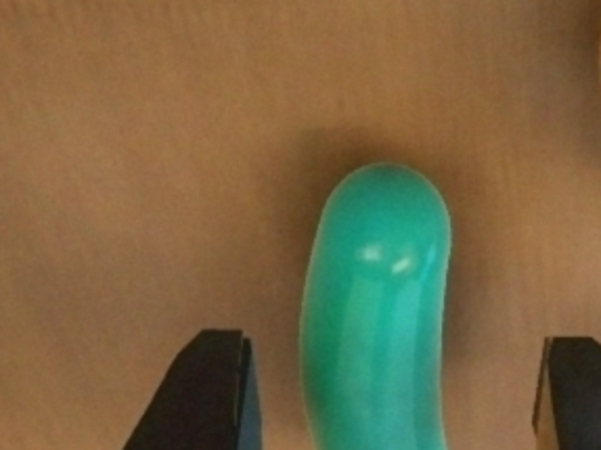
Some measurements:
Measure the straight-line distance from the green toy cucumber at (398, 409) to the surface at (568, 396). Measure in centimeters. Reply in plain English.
Around 2.7 centimeters.
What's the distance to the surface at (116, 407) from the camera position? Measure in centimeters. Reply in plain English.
Its depth is about 18.4 centimeters.
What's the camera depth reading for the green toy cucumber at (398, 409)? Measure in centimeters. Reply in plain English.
14.5 centimeters, roughly.
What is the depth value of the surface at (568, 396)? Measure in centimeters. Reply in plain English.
I'd estimate 13.3 centimeters.
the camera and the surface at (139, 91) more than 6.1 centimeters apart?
Yep
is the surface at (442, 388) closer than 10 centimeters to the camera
Nope
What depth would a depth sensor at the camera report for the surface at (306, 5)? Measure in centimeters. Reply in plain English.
I'd say 13.5 centimeters.
